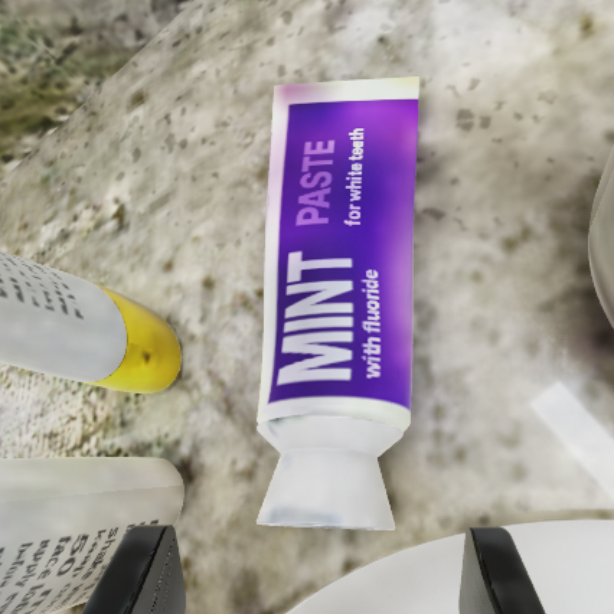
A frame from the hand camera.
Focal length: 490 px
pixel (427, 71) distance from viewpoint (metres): 0.166
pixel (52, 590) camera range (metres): 0.120
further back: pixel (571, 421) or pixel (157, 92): pixel (157, 92)
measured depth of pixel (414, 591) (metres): 0.206
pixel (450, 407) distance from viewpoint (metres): 0.132
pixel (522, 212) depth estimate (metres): 0.139
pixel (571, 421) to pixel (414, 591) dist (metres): 0.129
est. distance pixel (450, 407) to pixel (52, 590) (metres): 0.108
